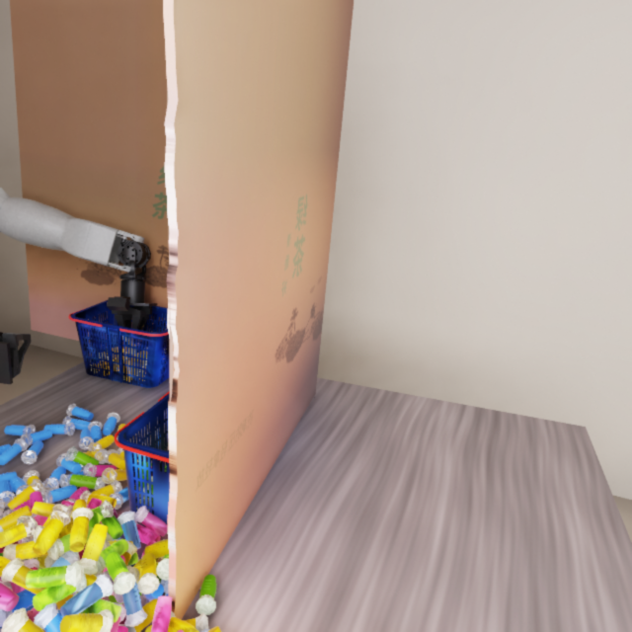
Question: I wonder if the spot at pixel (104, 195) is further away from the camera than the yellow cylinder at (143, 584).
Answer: Yes

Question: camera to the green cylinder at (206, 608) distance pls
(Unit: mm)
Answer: About 693 mm

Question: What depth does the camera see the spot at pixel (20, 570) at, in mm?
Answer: About 604 mm

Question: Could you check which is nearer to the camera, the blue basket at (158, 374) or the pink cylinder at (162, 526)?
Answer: The pink cylinder

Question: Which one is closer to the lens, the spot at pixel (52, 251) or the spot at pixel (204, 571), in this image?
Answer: The spot at pixel (204, 571)

